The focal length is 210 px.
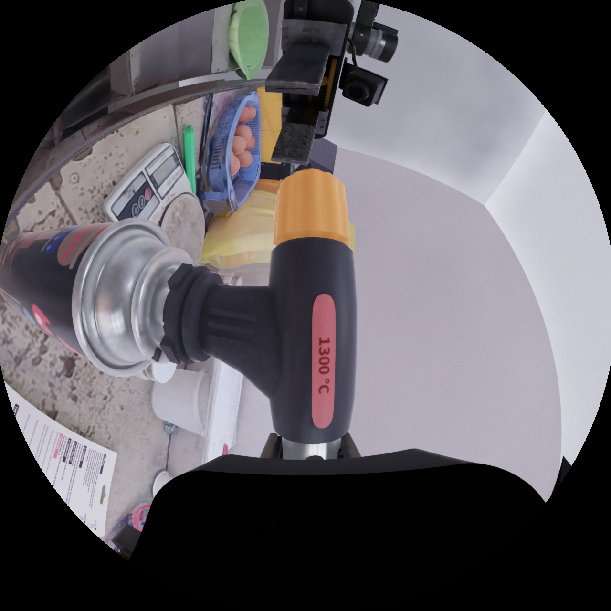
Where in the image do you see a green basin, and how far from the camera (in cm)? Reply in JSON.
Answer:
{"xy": [254, 70], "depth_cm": 32.4}

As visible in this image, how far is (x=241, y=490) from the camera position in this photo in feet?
0.052

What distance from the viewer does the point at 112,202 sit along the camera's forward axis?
0.141m

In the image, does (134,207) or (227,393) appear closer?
(134,207)

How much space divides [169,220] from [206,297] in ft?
0.838

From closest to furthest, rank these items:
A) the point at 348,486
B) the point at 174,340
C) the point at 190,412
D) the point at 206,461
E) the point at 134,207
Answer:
the point at 348,486, the point at 174,340, the point at 134,207, the point at 206,461, the point at 190,412

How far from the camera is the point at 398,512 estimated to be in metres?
0.014

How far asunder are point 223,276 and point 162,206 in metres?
0.261

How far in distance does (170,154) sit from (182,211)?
0.091 m

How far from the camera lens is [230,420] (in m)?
0.334

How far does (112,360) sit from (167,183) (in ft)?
0.927

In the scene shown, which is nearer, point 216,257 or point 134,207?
point 134,207

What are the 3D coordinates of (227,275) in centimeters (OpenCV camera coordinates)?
(-18.5, -7.2, 48.5)

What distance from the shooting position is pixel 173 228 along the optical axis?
251 millimetres

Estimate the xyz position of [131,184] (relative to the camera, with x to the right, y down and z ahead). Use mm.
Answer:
(-199, -139, 160)

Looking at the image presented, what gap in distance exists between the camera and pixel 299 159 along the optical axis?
0.363ft

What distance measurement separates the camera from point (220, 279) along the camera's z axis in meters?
0.076

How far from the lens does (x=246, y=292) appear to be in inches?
2.60
